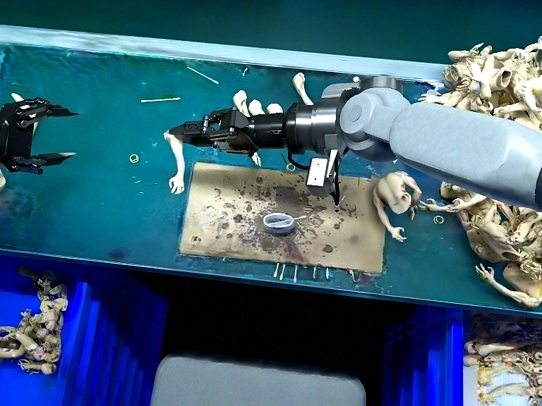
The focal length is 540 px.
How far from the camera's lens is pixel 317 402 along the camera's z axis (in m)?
1.176

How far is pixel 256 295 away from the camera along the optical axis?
1.527m

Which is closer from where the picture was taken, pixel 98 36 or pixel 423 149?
pixel 423 149

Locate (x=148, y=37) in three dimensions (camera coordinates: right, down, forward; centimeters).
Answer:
(-23.1, -31.3, 101.0)

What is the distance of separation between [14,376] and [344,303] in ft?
2.840

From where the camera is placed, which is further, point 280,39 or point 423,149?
point 280,39

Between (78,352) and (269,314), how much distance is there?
0.677 meters

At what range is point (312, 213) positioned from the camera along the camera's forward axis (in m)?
0.867

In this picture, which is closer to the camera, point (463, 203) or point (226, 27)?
point (463, 203)

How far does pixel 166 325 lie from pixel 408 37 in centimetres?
99.3

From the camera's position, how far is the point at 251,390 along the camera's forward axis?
46.79 inches

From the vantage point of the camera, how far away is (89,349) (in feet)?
3.172

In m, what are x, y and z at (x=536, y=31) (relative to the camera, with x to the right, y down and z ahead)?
(0.492, -0.318, 0.993)

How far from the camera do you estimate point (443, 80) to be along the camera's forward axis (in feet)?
3.122

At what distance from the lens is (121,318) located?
1143 millimetres

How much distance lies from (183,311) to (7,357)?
24.64 inches

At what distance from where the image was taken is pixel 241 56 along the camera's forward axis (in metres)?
0.979

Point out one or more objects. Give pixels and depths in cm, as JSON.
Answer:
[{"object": "stacked crate", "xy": [121, 359], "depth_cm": 119.1}]
